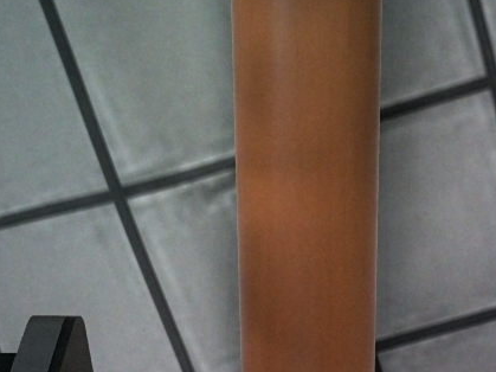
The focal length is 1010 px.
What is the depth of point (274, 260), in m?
0.176
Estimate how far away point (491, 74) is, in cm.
19.1
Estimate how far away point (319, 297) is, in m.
0.177
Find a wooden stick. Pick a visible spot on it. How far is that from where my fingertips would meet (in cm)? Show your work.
Where the fingertips would meet: at (296, 364), depth ≈ 15.1 cm
Wooden stick: at (323, 191), depth ≈ 17.1 cm
Forward = object depth − fingertip depth = 17.1 − 15.1 = 2.0 cm
Right of the fingertips ≈ 0.4 cm
Down from the fingertips ≈ -2.6 cm
Straight-line distance = √(forward² + right² + down²) = √(2.0² + 0.4² + (-2.6)²) = 3.3 cm
